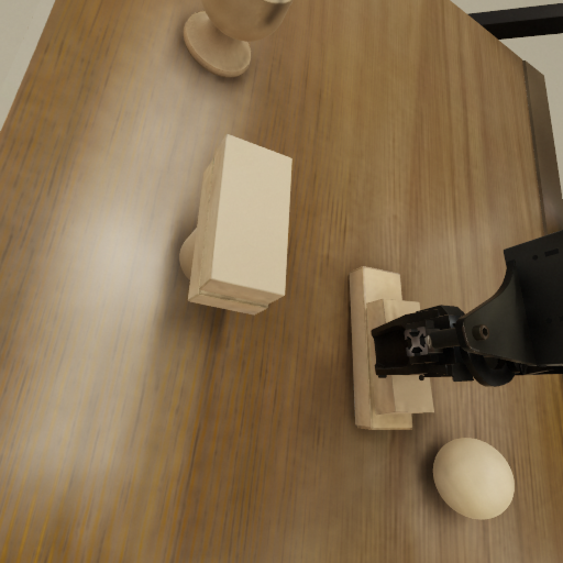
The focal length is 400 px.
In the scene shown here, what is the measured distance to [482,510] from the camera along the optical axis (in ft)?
0.682

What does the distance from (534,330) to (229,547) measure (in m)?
0.155

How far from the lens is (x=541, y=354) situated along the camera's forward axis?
0.144 metres

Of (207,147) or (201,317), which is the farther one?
(207,147)

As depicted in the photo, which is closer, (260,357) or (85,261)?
(85,261)

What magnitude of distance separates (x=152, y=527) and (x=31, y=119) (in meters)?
0.183

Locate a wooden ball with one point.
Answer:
(484, 485)

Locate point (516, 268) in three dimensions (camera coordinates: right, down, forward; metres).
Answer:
(0.091, -0.005, 0.154)

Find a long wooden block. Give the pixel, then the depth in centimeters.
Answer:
(384,285), 23.9 centimeters

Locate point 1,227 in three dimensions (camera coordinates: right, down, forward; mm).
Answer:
(-114, -22, 163)

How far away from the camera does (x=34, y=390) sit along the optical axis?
15.5cm

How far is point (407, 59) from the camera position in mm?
337

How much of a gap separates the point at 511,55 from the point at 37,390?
1.758 feet

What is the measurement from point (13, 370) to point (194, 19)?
0.207 metres

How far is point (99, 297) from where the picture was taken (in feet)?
0.571

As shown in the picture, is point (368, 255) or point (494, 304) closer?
point (494, 304)

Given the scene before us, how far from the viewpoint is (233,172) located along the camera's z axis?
0.502 feet

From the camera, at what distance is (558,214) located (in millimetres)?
399

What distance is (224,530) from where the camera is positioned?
0.576 ft
